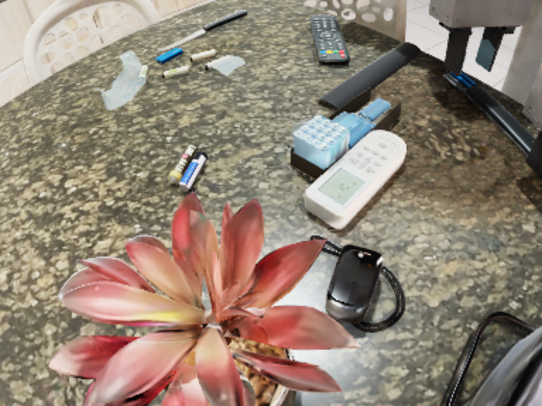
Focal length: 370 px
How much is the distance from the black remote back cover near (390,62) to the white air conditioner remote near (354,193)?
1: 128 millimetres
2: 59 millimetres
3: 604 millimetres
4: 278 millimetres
4
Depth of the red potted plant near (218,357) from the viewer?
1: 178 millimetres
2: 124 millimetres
2
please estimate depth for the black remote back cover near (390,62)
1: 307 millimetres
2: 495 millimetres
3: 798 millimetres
2
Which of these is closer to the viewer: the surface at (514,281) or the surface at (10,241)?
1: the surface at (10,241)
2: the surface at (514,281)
2
